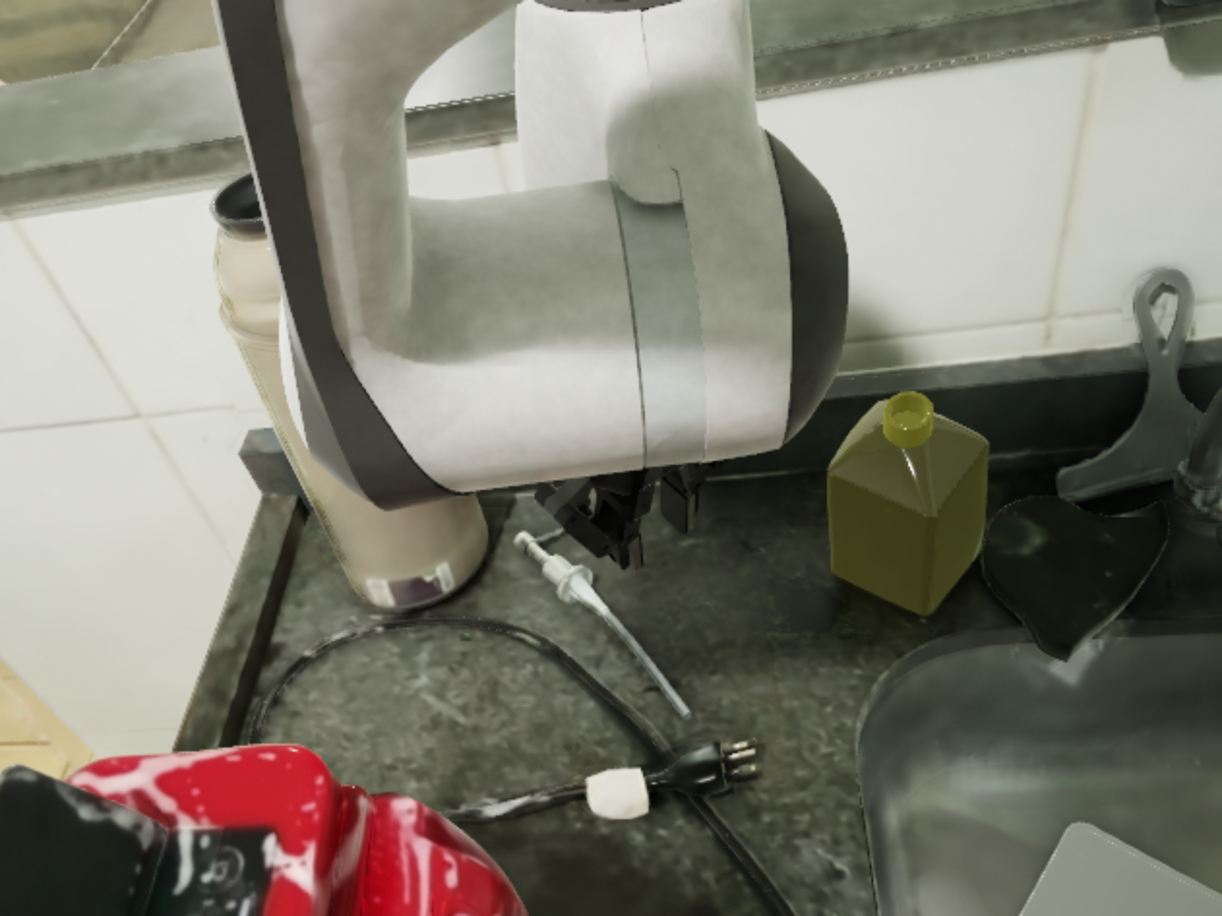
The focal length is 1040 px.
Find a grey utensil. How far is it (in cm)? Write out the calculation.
Position in the image: (1162, 423)
Edges: (1109, 495), (1194, 299)
Size in pixels = √((1194 - 1109)² + (495 - 299)²) = 214 px
True size ≈ 12.8 cm
Depth = focal length × true size / size in pixels = 1040 × 12.8 / 214 = 62.2 cm
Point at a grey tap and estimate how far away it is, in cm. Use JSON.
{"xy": [1219, 502], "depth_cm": 58.4}
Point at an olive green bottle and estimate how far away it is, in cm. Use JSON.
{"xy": [885, 533], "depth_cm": 60.1}
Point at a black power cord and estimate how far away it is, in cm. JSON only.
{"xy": [630, 785], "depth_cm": 57.7}
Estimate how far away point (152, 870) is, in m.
0.305
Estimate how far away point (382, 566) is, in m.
0.680
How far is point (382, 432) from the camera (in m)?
0.308
